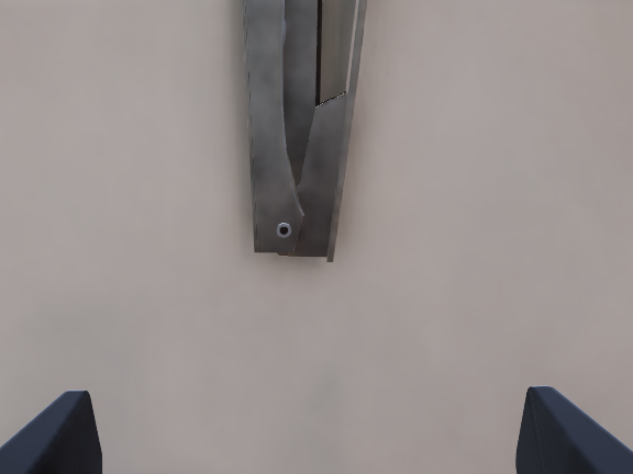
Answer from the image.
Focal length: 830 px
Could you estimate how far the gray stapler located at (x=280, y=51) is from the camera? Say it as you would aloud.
eighteen centimetres

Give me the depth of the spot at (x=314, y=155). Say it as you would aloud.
eighteen centimetres

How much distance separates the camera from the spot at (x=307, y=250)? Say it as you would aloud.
nineteen centimetres

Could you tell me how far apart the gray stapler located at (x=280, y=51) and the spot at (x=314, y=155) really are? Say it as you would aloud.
two centimetres

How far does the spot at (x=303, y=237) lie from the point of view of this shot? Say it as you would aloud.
eighteen centimetres

